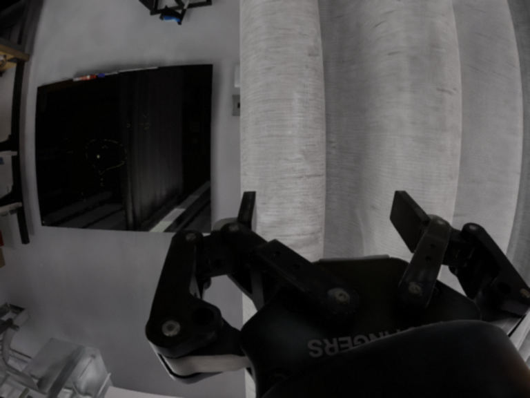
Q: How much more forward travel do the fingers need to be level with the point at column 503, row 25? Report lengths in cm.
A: Close to 15.2 centimetres.
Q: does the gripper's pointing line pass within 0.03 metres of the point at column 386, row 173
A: No.
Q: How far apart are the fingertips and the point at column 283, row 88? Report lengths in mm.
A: That's about 113 millimetres.
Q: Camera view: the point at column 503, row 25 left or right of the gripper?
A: The answer is right.
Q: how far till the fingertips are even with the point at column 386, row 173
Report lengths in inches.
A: About 3.2 inches along the axis.
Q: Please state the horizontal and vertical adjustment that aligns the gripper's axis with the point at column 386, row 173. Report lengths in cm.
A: Shift 8.2 centimetres right and 1.4 centimetres down.
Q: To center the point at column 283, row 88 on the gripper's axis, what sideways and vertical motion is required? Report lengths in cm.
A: Go 2.3 centimetres left and 6.1 centimetres up.
